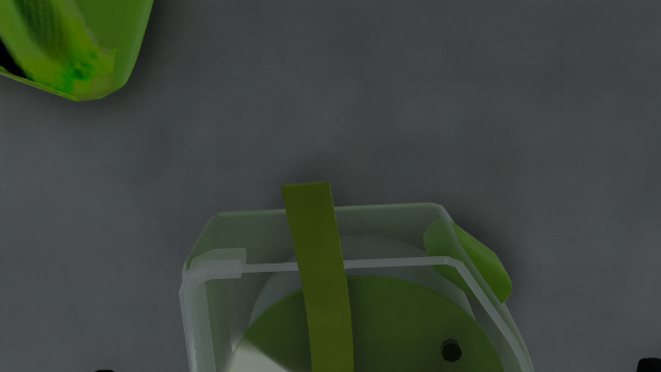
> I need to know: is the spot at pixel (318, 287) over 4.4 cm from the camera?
Yes.
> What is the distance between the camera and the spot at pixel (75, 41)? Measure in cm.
Approximately 10.0 cm.
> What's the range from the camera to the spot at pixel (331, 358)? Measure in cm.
The spot at pixel (331, 358) sits about 10.6 cm away.
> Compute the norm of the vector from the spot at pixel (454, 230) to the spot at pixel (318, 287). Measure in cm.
~2.8 cm
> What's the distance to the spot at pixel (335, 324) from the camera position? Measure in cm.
10.4 cm or so.
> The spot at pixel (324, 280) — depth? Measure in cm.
Depth: 10.1 cm.
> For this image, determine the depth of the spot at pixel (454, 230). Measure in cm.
Roughly 11.4 cm.
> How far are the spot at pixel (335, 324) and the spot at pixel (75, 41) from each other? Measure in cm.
They're about 6.1 cm apart.
